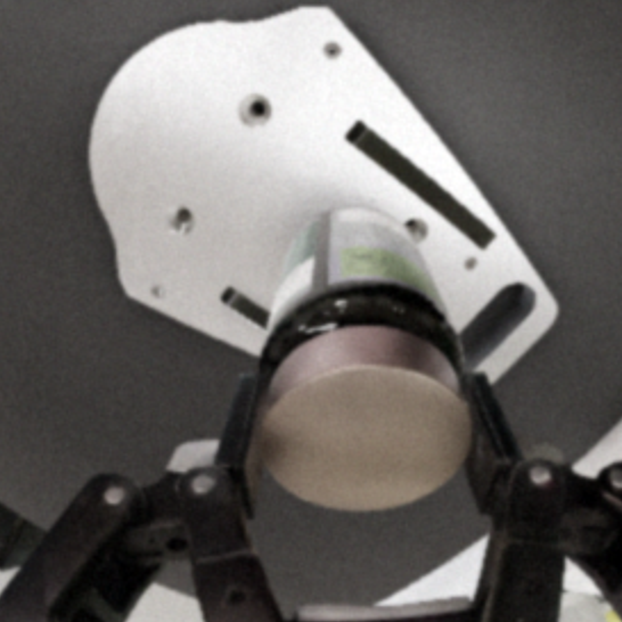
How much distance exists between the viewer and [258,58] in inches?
7.41

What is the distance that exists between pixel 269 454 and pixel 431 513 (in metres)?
0.33

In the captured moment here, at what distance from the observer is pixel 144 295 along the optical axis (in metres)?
0.25

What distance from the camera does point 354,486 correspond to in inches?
4.75

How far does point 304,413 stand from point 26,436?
0.38m

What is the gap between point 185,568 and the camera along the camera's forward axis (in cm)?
45.3

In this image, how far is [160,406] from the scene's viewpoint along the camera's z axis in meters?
0.33

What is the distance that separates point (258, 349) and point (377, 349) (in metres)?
0.17

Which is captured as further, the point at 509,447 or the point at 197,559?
the point at 509,447

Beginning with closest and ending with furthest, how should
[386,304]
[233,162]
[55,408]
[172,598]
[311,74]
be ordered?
[386,304], [311,74], [233,162], [55,408], [172,598]

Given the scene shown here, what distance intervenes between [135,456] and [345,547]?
214 mm

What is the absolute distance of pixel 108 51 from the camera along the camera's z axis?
0.671ft

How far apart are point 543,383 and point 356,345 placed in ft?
0.85

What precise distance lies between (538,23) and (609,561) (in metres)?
0.24

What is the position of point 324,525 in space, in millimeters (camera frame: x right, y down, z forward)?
(10, 198, 392)

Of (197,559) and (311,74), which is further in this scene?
(311,74)

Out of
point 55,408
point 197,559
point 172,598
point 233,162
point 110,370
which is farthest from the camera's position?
point 172,598

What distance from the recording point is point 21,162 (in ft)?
0.78

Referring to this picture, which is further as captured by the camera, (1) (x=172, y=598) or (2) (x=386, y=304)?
(1) (x=172, y=598)

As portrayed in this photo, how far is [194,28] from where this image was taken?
0.595ft

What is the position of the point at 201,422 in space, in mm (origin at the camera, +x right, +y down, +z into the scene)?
(-81, 85, 330)

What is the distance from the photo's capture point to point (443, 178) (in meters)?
0.21

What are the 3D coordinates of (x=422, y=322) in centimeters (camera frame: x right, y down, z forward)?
(3.0, 0.4, 12.3)
